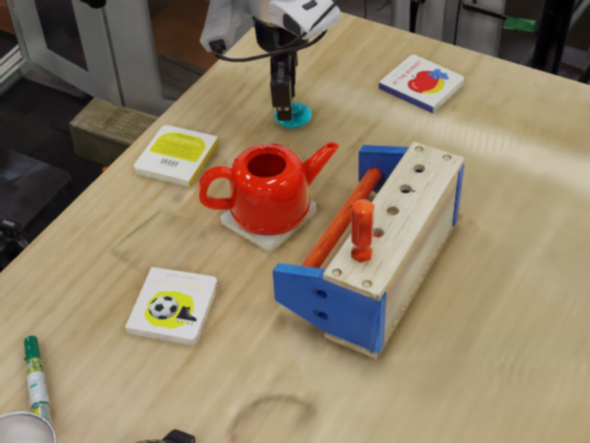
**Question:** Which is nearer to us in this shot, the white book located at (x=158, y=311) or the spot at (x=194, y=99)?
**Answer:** the white book located at (x=158, y=311)

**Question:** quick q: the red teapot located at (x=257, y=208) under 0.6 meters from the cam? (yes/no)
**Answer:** no

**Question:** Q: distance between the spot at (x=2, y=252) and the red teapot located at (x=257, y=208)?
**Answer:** 0.50 meters

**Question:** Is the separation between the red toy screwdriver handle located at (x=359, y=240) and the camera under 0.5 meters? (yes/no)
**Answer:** no

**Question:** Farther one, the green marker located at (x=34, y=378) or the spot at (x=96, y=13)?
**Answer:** the spot at (x=96, y=13)

